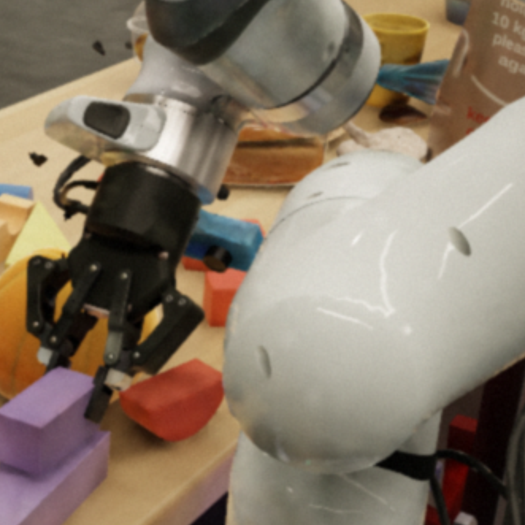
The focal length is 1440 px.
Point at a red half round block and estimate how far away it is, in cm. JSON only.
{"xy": [191, 405], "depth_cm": 106.8}
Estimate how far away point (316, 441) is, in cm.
66.2
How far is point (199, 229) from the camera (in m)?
1.050
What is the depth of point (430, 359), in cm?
65.8
